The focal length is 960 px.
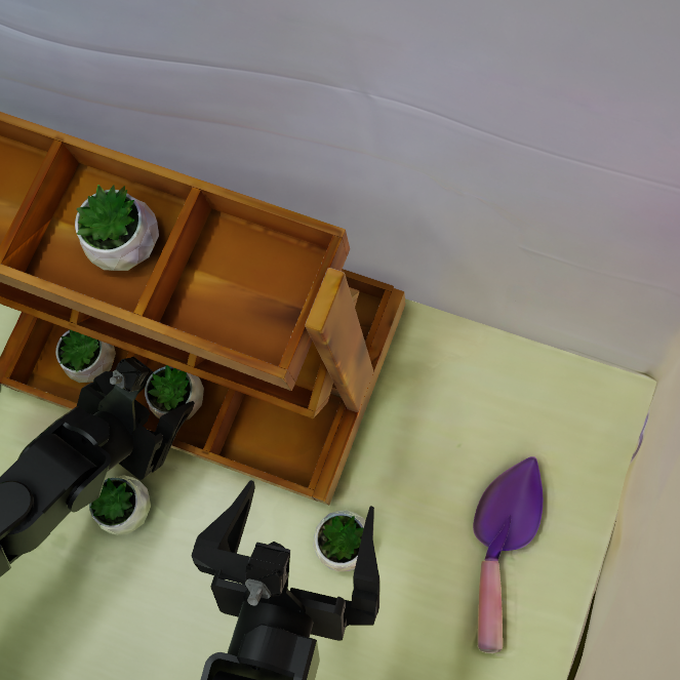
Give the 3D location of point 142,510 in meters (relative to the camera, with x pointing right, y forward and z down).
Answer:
(-0.222, 1.088, 0.191)

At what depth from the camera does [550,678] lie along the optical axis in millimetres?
1029

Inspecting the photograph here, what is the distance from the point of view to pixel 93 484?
0.958 m

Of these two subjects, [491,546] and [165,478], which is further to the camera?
[165,478]

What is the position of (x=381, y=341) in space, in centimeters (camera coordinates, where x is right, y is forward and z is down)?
(4.7, 109.2, 0.1)

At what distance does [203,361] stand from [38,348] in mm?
316

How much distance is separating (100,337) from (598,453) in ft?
1.840

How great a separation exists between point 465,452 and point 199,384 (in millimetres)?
315

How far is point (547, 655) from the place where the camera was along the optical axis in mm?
1035

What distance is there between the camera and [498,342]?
3.707ft

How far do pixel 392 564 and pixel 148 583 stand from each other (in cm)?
27.6

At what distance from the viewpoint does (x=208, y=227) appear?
822mm

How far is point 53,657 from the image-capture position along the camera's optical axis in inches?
42.61

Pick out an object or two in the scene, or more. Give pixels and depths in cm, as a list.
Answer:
- purple trowel [512, 527]: 107.0 cm

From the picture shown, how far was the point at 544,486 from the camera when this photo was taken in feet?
3.548

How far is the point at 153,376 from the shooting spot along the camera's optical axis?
1.085 meters

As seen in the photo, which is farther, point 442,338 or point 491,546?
point 442,338

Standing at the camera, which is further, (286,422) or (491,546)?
(286,422)
